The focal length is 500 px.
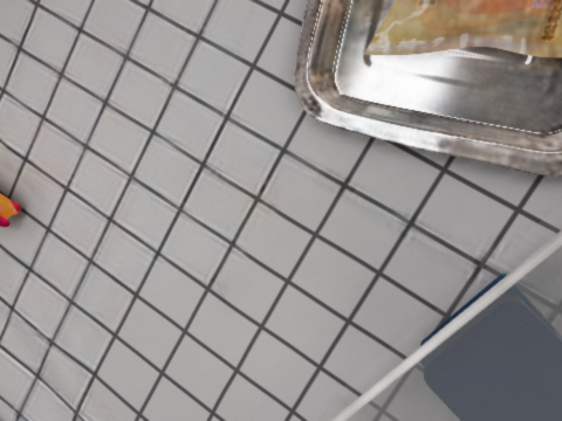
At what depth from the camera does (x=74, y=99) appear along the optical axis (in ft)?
1.269

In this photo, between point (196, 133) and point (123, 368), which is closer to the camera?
point (196, 133)

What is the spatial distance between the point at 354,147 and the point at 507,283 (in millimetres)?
139

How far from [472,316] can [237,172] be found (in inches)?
7.37

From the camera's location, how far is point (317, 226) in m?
0.331

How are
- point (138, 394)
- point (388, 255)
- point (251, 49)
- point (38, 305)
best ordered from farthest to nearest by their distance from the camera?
point (38, 305), point (138, 394), point (251, 49), point (388, 255)

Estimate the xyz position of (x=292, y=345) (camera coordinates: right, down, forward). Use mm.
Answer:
(8, 92, 341)

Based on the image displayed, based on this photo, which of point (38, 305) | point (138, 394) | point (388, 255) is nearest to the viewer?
point (388, 255)

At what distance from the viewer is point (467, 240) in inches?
11.92

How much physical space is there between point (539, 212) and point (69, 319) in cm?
34.8

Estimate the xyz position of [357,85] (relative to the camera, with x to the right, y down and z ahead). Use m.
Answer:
(0.048, -0.078, 0.314)

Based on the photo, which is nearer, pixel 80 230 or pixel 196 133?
pixel 196 133

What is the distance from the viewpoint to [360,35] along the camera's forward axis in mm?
312

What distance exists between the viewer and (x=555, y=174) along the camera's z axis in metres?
0.271

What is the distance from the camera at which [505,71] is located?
287mm

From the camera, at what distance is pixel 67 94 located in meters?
0.389

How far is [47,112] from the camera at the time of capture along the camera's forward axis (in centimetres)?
39.5

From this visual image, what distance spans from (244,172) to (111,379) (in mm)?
196

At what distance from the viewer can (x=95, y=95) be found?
0.380 m

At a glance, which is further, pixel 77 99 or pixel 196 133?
pixel 77 99

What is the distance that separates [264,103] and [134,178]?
115 mm

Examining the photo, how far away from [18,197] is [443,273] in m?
0.336

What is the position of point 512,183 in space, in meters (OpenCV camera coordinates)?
(0.135, -0.016, 0.294)
